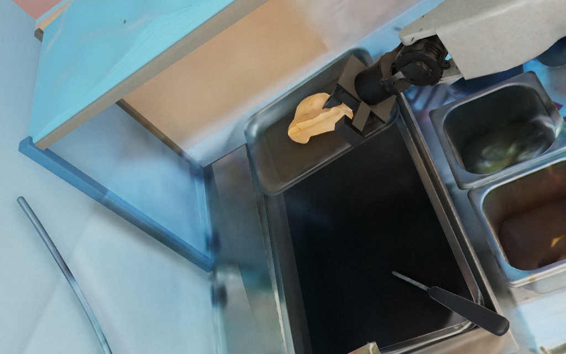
The distance from the camera to the point at (454, 268) is 82.8cm.
The camera's distance to the rectangular metal container seen at (502, 126) comes out to 94.7cm.
The range from the camera to the point at (501, 156) is 91.9cm.
